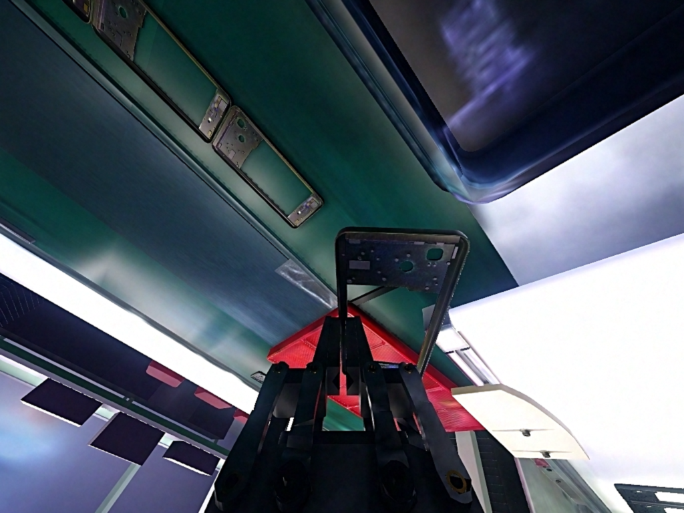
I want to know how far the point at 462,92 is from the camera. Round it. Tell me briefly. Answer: It's 3 inches away.
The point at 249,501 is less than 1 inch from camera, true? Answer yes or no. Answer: no
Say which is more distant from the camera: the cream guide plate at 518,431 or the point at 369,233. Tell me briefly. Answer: Probably the cream guide plate at 518,431.
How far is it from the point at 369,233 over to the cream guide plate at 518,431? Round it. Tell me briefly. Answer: Estimated: 17 inches.
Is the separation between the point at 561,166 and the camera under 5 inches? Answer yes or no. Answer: no
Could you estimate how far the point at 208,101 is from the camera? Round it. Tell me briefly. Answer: Close to 11 inches.
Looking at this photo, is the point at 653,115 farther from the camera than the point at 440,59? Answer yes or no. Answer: yes
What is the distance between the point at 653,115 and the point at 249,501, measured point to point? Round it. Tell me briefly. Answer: It comes to 16 inches.
